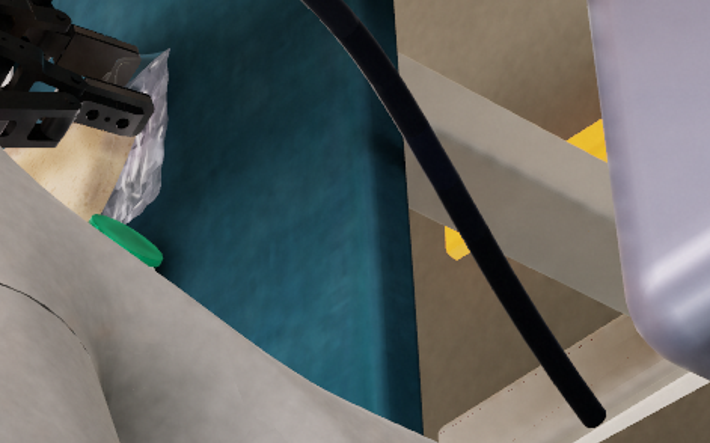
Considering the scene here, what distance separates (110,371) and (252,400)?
41 millimetres

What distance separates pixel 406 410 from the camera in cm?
119.5

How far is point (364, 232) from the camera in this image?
1.237 metres

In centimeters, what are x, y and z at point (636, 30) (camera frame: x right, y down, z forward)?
(10.6, -7.2, 109.5)

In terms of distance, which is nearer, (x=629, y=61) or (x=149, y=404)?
(x=149, y=404)

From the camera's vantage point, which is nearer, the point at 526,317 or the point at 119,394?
the point at 119,394

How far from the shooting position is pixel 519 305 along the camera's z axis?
1.328 m

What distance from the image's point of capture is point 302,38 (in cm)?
132.8

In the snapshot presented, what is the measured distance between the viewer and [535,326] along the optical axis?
4.392 ft

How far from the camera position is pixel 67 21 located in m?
1.390

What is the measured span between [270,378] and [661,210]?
285mm

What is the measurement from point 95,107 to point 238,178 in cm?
8.4

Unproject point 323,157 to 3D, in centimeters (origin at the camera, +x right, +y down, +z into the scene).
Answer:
(-1.4, -2.8, 127.9)

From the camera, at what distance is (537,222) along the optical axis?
1983mm

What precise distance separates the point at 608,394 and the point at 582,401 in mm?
791

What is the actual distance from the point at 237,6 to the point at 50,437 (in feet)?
2.322

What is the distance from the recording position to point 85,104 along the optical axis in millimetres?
1358

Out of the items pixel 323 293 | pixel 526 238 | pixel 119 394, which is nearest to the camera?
pixel 119 394

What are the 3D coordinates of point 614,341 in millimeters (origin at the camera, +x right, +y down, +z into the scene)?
(193, 89, 2175)

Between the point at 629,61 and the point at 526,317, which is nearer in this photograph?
the point at 629,61

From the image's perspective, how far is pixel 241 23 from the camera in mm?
1373

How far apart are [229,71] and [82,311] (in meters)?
0.605

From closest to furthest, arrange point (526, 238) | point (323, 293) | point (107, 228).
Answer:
1. point (323, 293)
2. point (107, 228)
3. point (526, 238)
